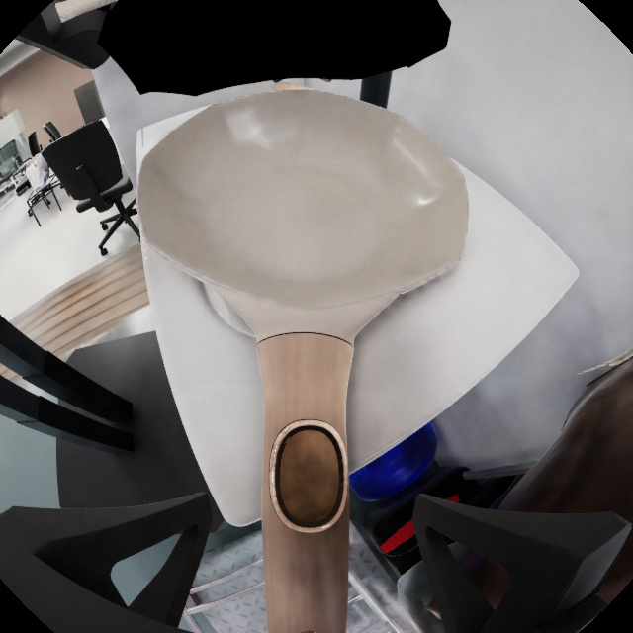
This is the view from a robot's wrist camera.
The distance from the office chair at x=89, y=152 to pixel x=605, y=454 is two hundred ten centimetres.
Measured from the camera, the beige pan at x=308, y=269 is twenty-seven centimetres away.
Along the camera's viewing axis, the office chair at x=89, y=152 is one hundred seven centimetres out.
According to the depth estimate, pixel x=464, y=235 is twenty centimetres from the camera.
